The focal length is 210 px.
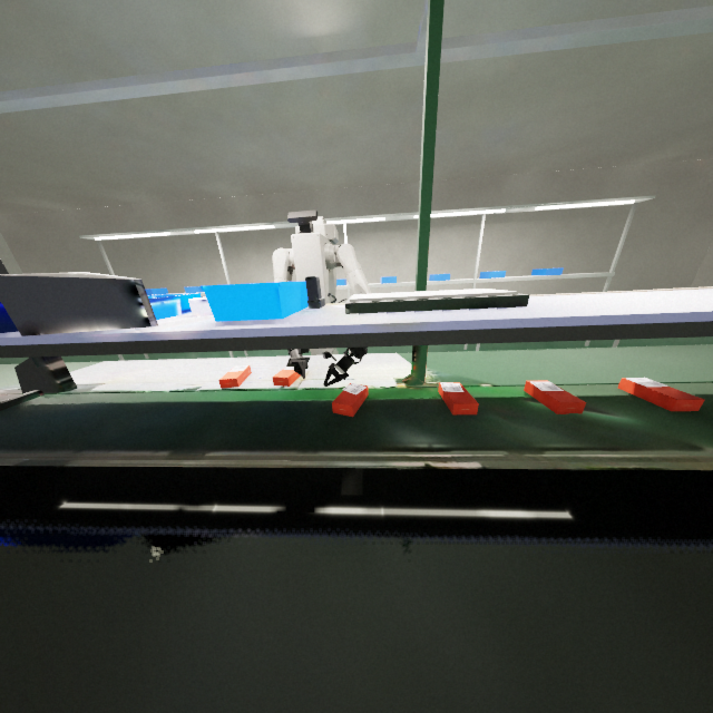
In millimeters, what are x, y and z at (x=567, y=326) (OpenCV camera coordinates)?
(482, -67, 485)

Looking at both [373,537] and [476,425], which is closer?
[373,537]

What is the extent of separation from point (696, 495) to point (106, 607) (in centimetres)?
122.2

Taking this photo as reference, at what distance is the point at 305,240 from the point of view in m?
1.265

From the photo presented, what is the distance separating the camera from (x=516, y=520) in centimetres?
45.7

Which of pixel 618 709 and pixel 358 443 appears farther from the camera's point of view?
pixel 358 443

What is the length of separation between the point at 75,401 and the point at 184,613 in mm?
1358

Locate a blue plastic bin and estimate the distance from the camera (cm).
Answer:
(222,296), 61.2 cm

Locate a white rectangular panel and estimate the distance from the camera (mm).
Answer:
(443, 295), 641 mm

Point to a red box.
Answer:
(695, 407)

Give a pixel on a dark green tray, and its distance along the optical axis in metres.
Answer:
(466,302), 0.625 metres

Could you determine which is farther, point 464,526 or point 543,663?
point 464,526

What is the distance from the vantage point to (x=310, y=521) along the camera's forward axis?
47.5 centimetres

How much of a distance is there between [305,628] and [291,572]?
81 millimetres

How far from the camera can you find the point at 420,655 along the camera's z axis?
30.1 centimetres

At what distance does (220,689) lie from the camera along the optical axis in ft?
0.931

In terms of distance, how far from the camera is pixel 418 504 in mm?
500

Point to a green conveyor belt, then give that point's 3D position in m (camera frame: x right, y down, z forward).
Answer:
(656, 431), at (0.978, 0.245, 0.691)

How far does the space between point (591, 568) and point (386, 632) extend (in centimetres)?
38.0

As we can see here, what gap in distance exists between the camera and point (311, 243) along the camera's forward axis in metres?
1.268

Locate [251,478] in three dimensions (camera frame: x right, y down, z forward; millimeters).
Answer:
(-292, 338, 588)

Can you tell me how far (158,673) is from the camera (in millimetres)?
298
